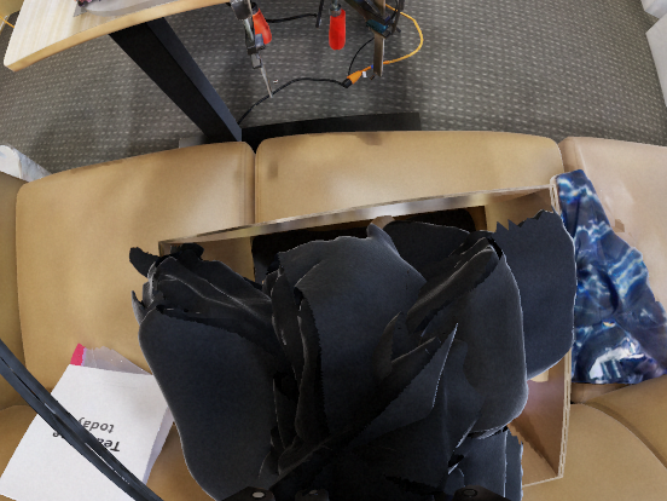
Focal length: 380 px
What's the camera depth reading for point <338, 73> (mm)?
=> 1122
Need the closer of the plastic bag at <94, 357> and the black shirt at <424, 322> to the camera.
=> black shirt
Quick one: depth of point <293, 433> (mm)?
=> 162
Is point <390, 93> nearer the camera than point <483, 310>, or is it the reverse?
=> point <483, 310>
